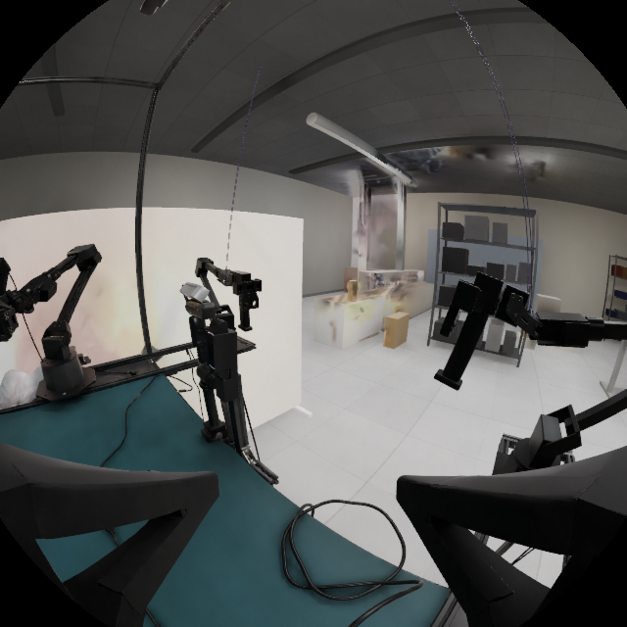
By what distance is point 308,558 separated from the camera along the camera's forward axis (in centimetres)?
22.0

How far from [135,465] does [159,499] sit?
1.512 ft

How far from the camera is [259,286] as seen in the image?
712 millimetres

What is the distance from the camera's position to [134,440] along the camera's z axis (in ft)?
1.29

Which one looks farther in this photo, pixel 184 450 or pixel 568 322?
pixel 184 450

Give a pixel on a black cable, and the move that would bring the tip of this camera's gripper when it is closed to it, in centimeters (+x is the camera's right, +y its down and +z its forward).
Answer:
[402, 541], offset (12.5, 25.0, 16.7)

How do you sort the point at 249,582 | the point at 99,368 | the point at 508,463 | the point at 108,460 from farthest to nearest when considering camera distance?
the point at 99,368
the point at 108,460
the point at 508,463
the point at 249,582

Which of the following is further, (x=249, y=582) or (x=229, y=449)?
(x=229, y=449)

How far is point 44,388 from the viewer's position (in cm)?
41.0

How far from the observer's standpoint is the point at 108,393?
52.9 cm

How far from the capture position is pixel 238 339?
0.98 m

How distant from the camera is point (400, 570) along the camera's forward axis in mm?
190

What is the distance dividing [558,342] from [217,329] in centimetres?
46.1

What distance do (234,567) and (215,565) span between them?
2.5 cm

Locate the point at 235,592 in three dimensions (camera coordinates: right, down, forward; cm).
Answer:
(-9.0, 32.1, 16.1)

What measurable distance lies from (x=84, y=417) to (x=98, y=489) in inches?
26.48

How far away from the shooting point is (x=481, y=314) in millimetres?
296

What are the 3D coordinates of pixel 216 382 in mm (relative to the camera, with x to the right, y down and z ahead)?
(-155, 110, 380)
